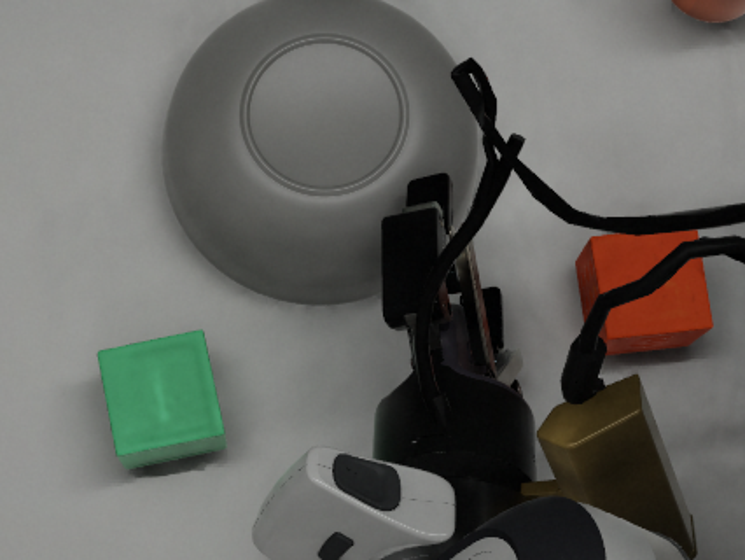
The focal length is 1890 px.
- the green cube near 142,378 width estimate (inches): 2.2
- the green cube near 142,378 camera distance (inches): 37.2
